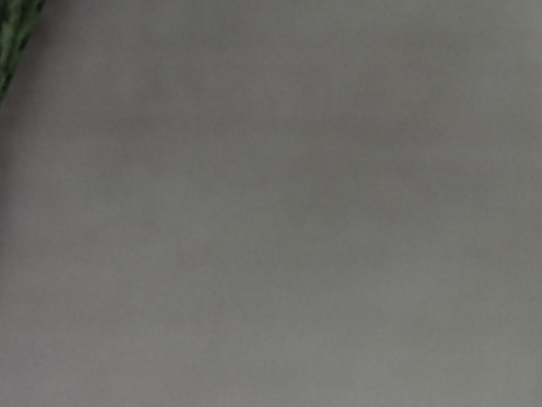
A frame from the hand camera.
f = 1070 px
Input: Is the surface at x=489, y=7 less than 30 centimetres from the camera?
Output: Yes.
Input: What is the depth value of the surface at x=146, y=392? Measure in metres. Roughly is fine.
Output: 0.16
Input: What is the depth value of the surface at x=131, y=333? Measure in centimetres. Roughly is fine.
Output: 16
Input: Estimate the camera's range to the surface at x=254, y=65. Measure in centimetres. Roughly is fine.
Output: 14
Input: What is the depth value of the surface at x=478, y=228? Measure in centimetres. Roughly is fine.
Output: 15
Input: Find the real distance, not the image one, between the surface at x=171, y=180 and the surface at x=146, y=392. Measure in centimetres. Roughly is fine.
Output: 3
